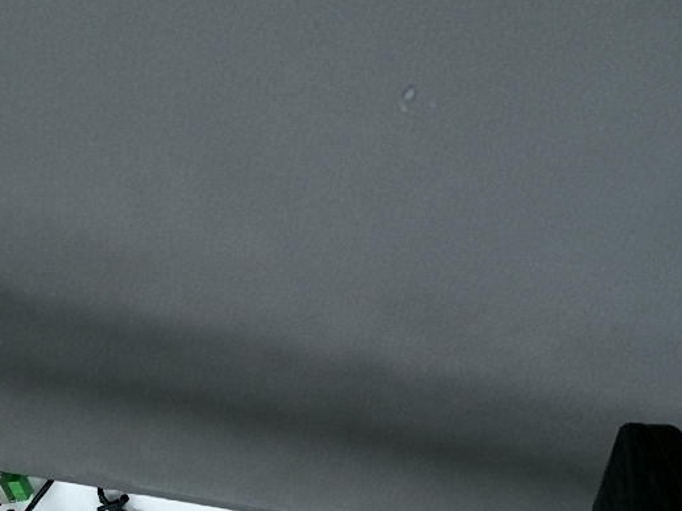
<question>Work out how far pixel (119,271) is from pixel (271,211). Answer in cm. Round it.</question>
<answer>14 centimetres</answer>
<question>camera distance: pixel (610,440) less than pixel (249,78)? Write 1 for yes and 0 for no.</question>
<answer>0</answer>
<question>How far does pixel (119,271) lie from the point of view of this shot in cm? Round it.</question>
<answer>57 centimetres</answer>
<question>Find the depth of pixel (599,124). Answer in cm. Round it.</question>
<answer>51 centimetres</answer>
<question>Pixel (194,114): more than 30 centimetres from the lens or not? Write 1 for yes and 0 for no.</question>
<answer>1</answer>
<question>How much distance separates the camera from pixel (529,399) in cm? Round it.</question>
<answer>62 centimetres</answer>
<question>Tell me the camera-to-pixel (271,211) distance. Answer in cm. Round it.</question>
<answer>55 centimetres</answer>
